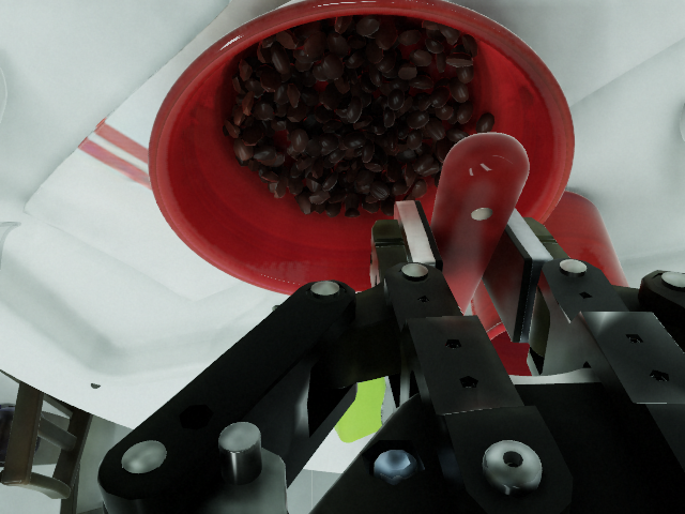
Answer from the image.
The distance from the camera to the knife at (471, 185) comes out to 125 millimetres.
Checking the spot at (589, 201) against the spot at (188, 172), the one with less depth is the spot at (188, 172).
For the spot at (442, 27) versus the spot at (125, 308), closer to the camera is the spot at (442, 27).
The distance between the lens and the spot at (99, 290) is 404 millimetres.
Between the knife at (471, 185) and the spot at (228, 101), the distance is 172 millimetres.
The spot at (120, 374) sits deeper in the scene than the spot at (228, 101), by 179 millimetres.
